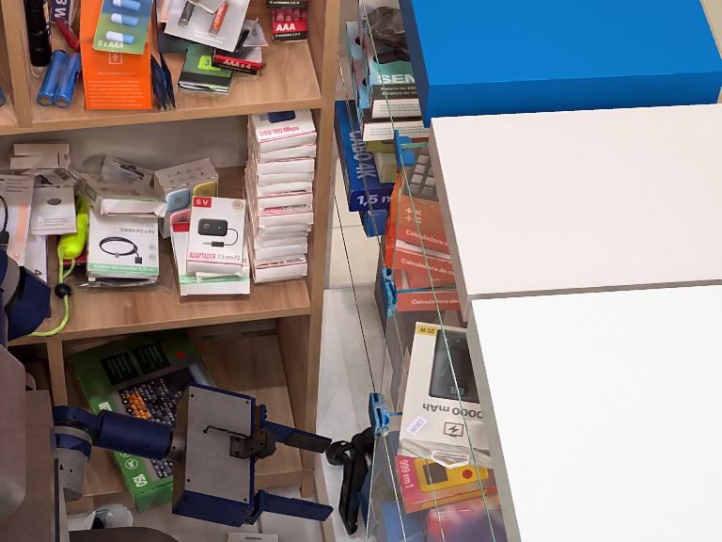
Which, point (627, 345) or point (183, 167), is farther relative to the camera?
point (183, 167)

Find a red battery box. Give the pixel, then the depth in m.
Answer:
(244, 57), 1.907 m

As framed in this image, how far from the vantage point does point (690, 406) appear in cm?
136.6

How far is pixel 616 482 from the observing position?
1317mm

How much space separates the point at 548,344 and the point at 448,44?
1.116ft

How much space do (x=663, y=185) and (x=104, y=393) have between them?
3.743 ft

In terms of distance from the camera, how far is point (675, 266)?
147.1 centimetres

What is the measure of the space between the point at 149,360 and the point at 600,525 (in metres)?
1.300

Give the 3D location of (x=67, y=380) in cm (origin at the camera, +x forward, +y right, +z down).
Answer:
(253.7, -41.7, 15.5)

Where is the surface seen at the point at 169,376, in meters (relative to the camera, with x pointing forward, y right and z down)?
(2.488, -0.266, 0.147)

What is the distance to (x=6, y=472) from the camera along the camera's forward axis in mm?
1391

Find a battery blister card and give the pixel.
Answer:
[114, 23]

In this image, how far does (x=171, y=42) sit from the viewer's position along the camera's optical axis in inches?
76.18

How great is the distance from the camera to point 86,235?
219.0cm

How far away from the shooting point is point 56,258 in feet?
7.255

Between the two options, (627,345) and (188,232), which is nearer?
(627,345)

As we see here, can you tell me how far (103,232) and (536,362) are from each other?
3.009ft

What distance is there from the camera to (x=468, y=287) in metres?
1.445

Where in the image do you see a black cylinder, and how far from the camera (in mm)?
(35,21), 1861 mm

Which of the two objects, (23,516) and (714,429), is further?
(23,516)
